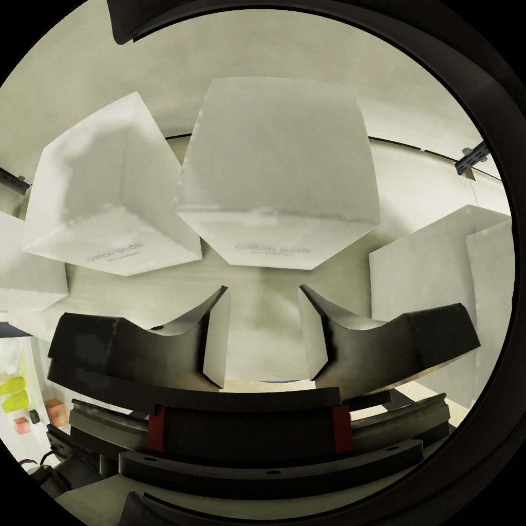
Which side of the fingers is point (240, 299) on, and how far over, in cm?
2.2 centimetres to the left.
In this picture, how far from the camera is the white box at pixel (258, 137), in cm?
8.4 centimetres.
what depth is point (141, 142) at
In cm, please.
10.4 centimetres.
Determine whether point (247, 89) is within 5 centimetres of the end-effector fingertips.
No.
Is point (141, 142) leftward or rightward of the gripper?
Left.
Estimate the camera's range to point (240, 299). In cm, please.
21.5 centimetres.
